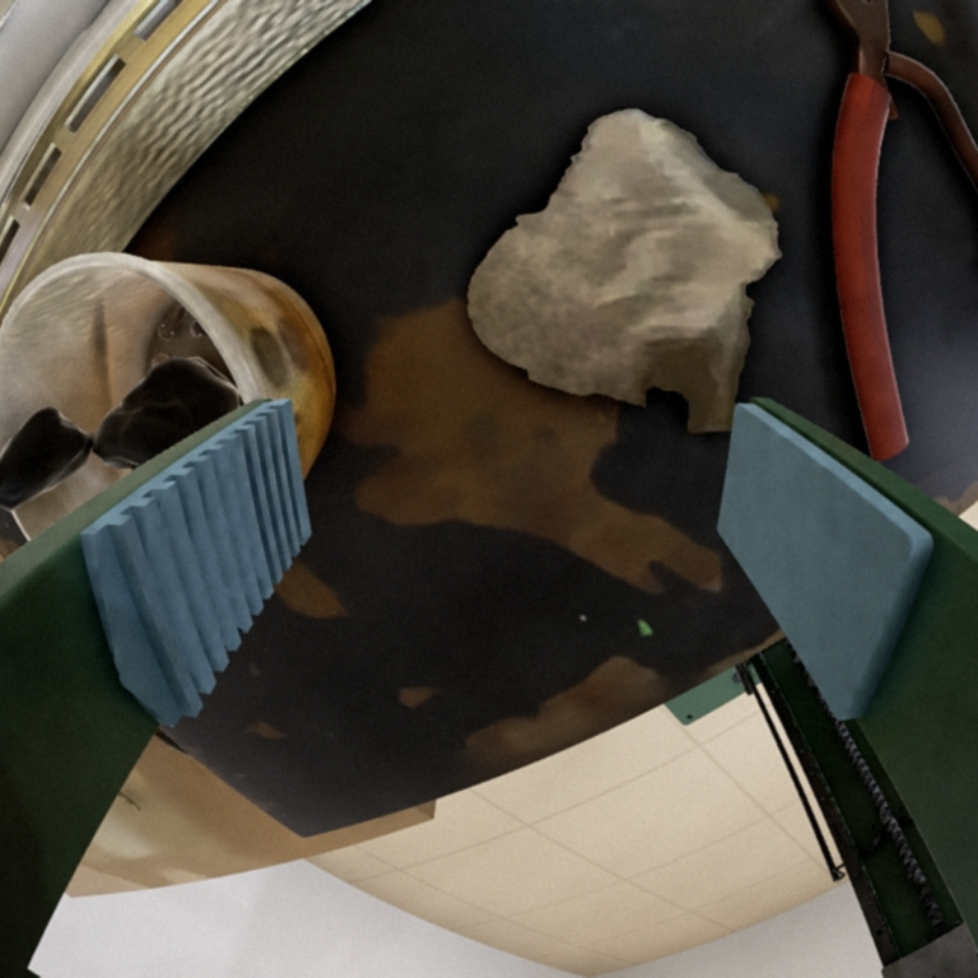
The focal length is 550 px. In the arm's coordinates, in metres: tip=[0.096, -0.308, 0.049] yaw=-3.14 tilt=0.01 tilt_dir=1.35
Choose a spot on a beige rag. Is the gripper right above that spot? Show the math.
Beige rag: at (573, 282)
Spot straight below the gripper: (512, 355)
Offset right in the picture ≈ 0.018 m
Offset up in the picture ≈ 0.026 m
Picture right, in the arm's axes = (cos(yaw), sin(yaw)) = (cos(-3.14), sin(-3.14)) = (-1.000, -0.002)
Picture up, in the arm's axes = (-sin(yaw), cos(yaw)) = (0.002, -1.000)
Move = offset right × picture right + offset up × picture up = 0.018 × (-1.000, -0.002) + 0.026 × (0.002, -1.000) = (-0.018, -0.026) m
Target = tip + move = (0.096, -0.308) + (-0.018, -0.026) = (0.078, -0.334) m
Distance to move = √((-0.018)² + (-0.026)²) = 0.032 m
Lined up (within 0.02 m)? 0.032 ≥ 0.02, so no
